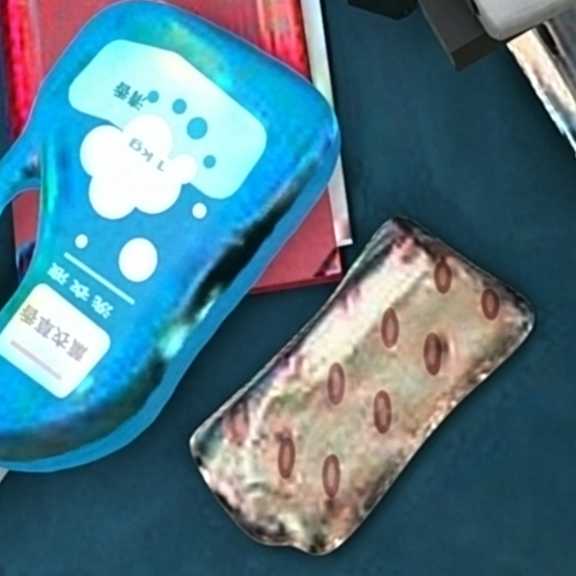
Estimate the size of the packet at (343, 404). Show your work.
Real span: about 16.6 cm
Endpoints: (236, 523), (472, 263)
Apparent span = sqrt((472 - 236)^2 + (523 - 263)^2) = 351 px
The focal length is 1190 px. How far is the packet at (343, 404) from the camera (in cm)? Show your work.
Depth = focal length * real span / apparent span = 1190 * 16.6 / 351 = 56.3 cm
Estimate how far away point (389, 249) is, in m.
0.572
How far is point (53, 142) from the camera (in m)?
0.546
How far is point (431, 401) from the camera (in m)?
0.552
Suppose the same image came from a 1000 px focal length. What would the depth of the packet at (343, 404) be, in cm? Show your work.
Depth = focal length * real span / apparent span = 1000 * 16.6 / 351 = 47.3 cm
